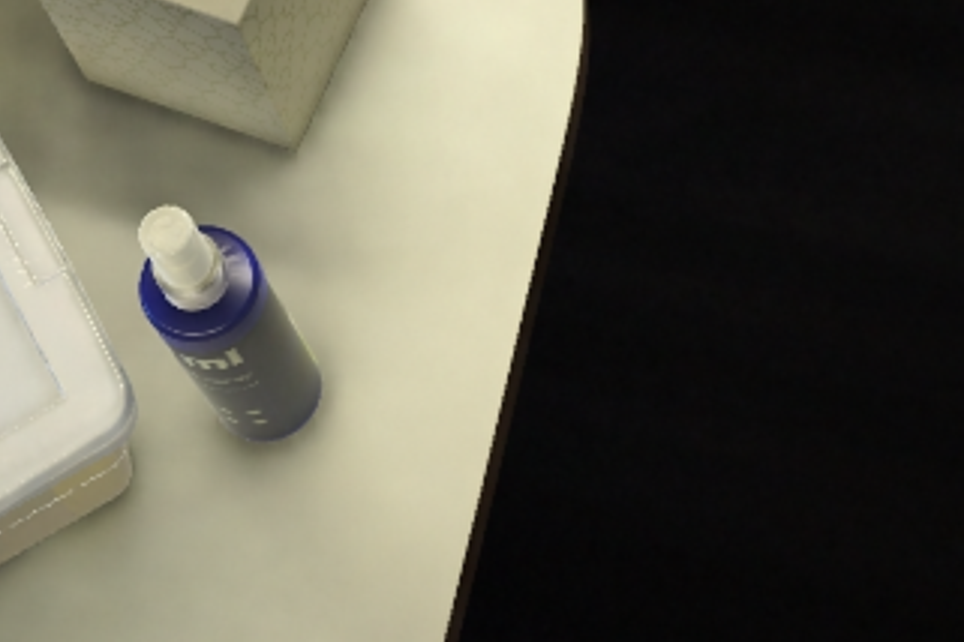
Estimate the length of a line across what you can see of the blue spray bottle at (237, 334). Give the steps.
Physical size ≈ 4.8 cm
Edge pixels: (186, 370), (282, 304)
Apparent size = √((282 − 186)² + (370 − 304)²) = 116 px
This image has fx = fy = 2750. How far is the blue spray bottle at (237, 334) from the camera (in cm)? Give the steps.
Depth = focal length × physical size ÷ apparent size = 2750 × 4.8 ÷ 116 = 113.8 cm
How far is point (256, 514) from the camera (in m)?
1.203
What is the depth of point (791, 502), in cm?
191.8
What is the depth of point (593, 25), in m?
2.104
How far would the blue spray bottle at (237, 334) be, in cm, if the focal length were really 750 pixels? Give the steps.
Depth = focal length × physical size ÷ apparent size = 750 × 4.8 ÷ 116 = 31.0 cm
